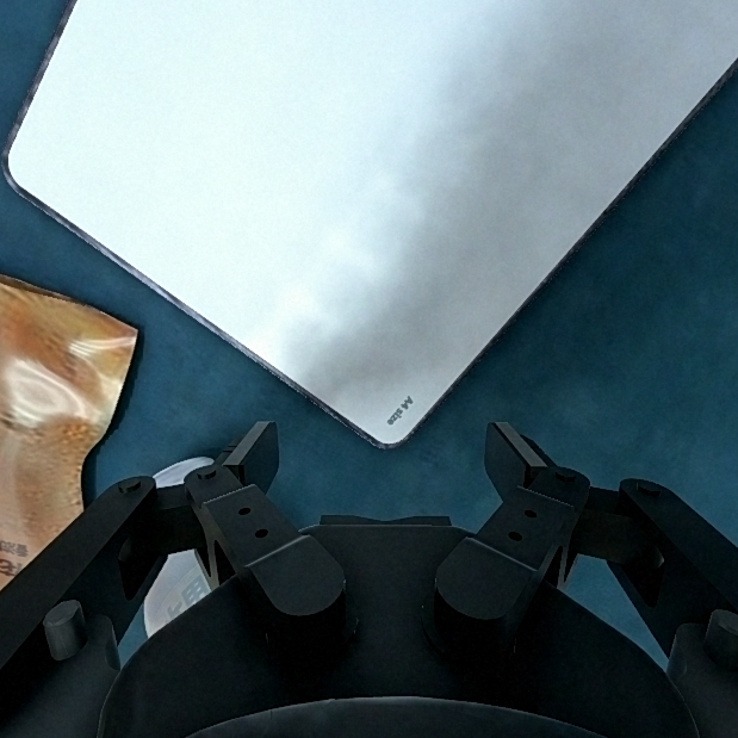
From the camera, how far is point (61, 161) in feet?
0.492

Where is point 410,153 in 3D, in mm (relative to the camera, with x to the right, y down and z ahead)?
(17, -91, 150)

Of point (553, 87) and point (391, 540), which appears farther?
point (553, 87)

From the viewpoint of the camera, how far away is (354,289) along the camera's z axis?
16.4 centimetres

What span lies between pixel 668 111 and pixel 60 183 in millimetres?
257

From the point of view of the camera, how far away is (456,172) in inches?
5.97

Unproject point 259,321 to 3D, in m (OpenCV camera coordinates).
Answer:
(-0.052, -0.023, 0.167)

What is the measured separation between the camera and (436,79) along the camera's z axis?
0.143m

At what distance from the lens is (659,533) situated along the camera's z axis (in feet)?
0.260

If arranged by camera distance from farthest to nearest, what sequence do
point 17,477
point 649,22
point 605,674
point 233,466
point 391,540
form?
point 17,477 → point 649,22 → point 233,466 → point 391,540 → point 605,674

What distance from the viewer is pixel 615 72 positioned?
0.143 metres

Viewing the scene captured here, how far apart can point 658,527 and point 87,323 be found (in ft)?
0.717

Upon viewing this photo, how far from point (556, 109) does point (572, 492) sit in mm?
150

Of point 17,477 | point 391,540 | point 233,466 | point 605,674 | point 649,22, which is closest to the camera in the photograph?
point 605,674

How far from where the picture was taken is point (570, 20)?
138 mm

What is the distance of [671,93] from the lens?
5.69 inches

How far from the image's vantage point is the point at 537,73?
0.468ft

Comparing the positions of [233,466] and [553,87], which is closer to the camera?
[233,466]

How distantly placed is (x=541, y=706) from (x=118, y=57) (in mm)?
229

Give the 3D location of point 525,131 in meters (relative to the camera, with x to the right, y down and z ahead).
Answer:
(0.065, -0.098, 0.148)

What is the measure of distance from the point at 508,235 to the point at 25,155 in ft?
0.690

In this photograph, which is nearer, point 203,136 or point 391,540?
point 391,540

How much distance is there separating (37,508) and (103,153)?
177 millimetres
